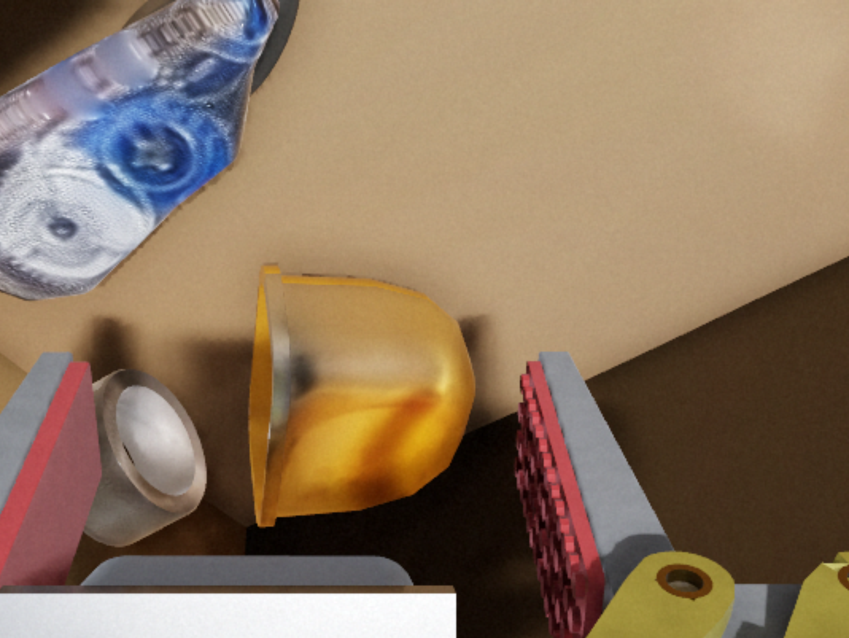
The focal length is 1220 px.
### I'm trying to aim at the correction tape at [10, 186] — tell me the sideways and up/down shift. (Unit: centimeters)
Left: 5.8 centimetres, up: 2.1 centimetres.

### If I wanted my jaws lined up with the point at [457, 541], how far would I slide sideways (centimeters)?
Right: 3.4 centimetres.

### I need the distance between the fingertips and the orange container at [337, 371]. (Unit: centimeters)
5.8 centimetres.

### What movement along the gripper's own three axes takes its tips to the point at [840, 435] (centimeters)?
Right: 11.1 centimetres, down: 3.4 centimetres, forward: 4.7 centimetres.

### Which side of the fingers is the point at [223, 317] on, and how far over (centimeters)?
Left: 2.4 centimetres.

### Forward gap along the tool axis between gripper tips and the correction tape (centimeters)?
4.7 centimetres.

